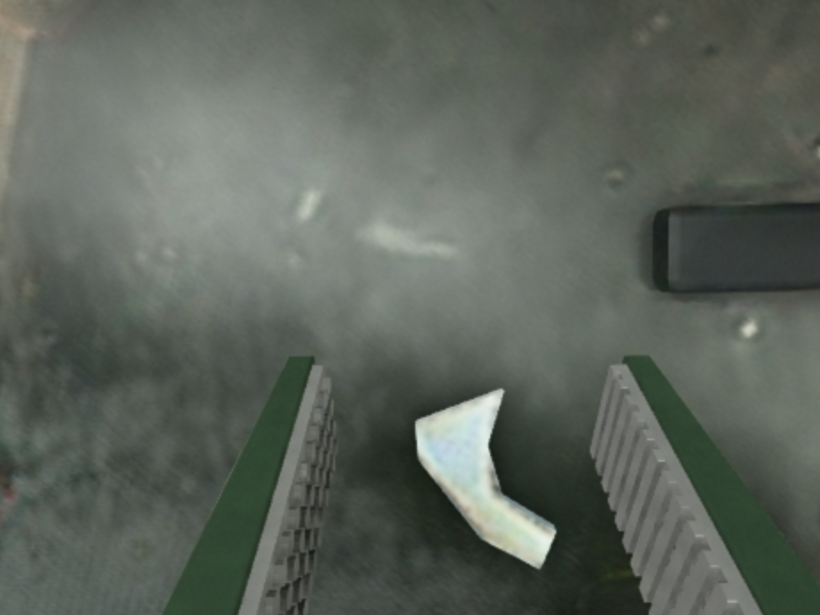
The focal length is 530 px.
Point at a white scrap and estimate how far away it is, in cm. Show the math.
Location: (467, 453)
Endpoints: (454, 406), (508, 552)
Size in pixels = sqrt((508 - 454)^2 + (552 - 406)^2) = 156 px
True size: about 4.4 cm
Distance = focal length * true size / size in pixels = 530 * 4.4 / 156 = 14.9 cm
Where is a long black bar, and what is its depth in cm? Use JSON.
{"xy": [728, 261], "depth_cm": 12.9}
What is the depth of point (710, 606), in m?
0.062
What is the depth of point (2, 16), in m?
0.139
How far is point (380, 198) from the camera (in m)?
0.141
